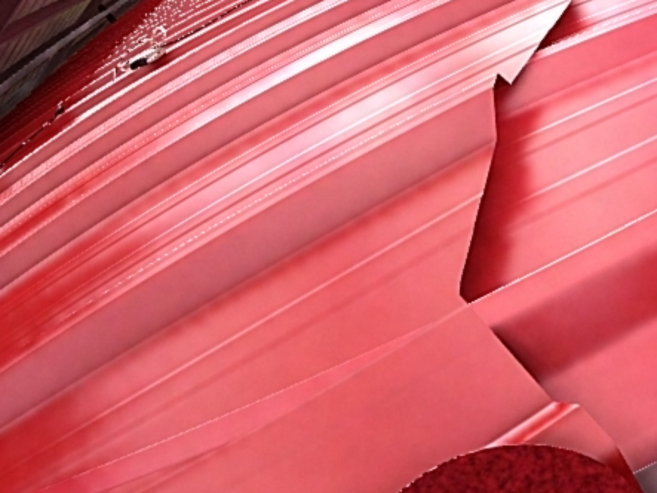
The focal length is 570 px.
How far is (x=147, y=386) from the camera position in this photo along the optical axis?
33.3 centimetres

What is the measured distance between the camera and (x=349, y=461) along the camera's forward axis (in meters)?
0.231

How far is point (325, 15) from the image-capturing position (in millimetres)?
835

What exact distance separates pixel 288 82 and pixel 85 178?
362 mm

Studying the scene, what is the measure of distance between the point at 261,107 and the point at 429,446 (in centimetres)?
46.2

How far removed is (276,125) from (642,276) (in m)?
0.418

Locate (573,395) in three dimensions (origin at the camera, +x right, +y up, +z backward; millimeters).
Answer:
(108, -67, -233)

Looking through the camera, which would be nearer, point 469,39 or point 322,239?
point 322,239

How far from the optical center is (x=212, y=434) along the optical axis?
0.278 metres

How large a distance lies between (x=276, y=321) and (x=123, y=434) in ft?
0.371

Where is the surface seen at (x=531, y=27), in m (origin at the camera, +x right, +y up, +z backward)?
(0.198, 0.220, -0.518)

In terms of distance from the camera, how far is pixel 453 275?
11.46 inches

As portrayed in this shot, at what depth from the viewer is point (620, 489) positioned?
5.93 inches

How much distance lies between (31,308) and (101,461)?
275 millimetres

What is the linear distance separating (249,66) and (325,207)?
1.724 ft

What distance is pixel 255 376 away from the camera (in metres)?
0.299

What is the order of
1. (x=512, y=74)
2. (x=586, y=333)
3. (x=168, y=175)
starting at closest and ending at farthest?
(x=586, y=333)
(x=512, y=74)
(x=168, y=175)

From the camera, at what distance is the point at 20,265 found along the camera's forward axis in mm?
599

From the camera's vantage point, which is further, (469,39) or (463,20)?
(463,20)

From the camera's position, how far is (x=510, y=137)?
428 millimetres

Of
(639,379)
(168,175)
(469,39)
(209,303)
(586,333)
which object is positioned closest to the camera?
(639,379)

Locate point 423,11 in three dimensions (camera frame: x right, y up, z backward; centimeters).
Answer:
(10.4, 27.1, -61.6)

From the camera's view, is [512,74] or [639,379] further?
[512,74]
